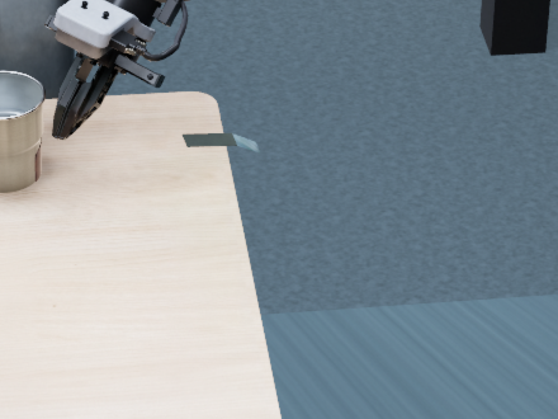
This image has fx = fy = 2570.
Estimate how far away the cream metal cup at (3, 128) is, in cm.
229.4
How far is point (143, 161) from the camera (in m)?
2.314
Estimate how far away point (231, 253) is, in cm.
220.5
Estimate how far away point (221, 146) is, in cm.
233.9
